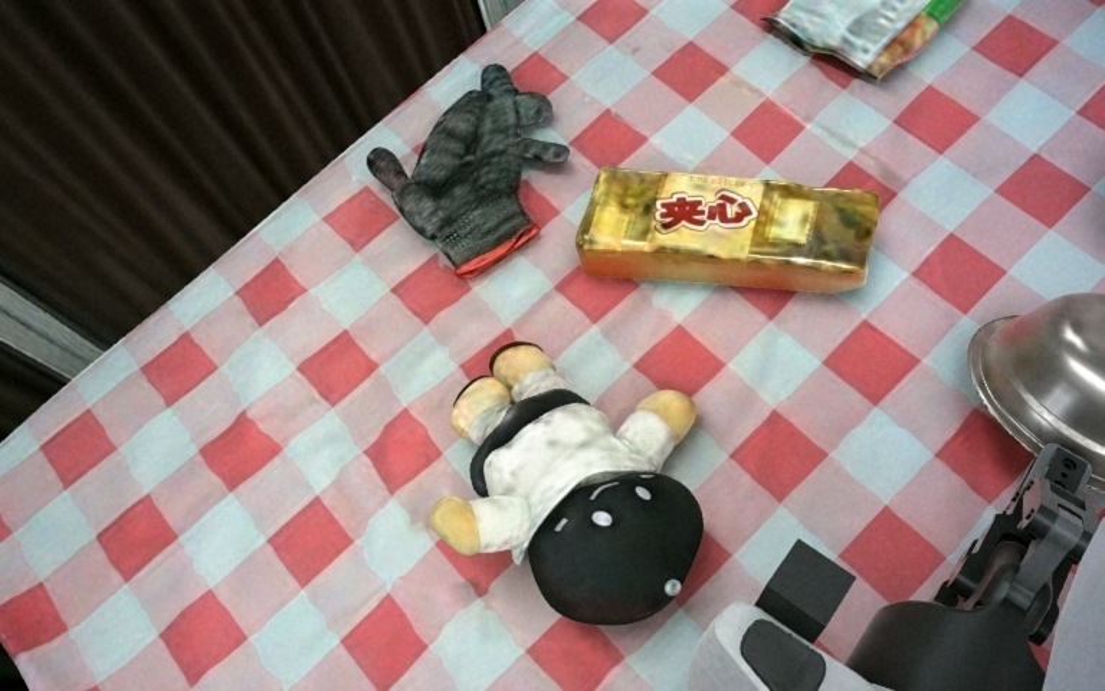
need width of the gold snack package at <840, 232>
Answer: Side to side, the width of the gold snack package at <840, 232> is about 6.6 cm.
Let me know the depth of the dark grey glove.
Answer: The distance from the camera to the dark grey glove is 59.4 cm.
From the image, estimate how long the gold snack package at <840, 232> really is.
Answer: Measured along its longest side, the gold snack package at <840, 232> is about 17.0 cm.
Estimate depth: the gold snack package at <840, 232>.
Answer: The image puts the gold snack package at <840, 232> at a depth of 51.9 cm.
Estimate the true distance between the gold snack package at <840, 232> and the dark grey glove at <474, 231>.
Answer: The estimated distance from the dark grey glove at <474, 231> to the gold snack package at <840, 232> is 23.2 cm.
